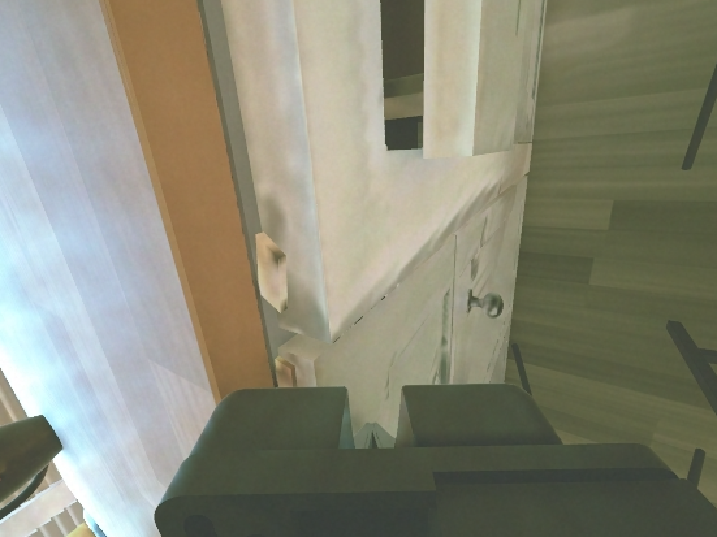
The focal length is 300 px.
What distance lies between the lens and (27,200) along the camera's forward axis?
13.8 centimetres

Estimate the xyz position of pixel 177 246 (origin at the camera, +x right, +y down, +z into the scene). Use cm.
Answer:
(-4.9, -0.6, 8.4)

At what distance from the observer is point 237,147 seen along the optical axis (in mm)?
95

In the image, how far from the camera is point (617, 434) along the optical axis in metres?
0.909

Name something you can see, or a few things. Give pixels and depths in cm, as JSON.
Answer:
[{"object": "dark green mug", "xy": [5, 468], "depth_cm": 34.8}]

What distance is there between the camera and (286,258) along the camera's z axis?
106 mm

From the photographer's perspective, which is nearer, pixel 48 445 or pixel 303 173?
pixel 303 173

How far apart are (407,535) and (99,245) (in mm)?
129

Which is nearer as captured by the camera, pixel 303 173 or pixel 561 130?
pixel 303 173

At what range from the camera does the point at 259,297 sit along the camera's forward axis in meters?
0.112

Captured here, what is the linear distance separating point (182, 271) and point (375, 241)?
0.230 feet

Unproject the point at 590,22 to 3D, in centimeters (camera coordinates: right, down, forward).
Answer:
(50.7, -54.0, 65.0)

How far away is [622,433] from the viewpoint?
0.900 metres

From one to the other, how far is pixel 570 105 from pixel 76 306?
94.8 cm

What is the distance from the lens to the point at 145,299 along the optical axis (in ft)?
0.347

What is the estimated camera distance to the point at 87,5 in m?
0.068

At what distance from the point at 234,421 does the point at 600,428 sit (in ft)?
4.126

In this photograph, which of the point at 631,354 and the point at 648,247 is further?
the point at 631,354
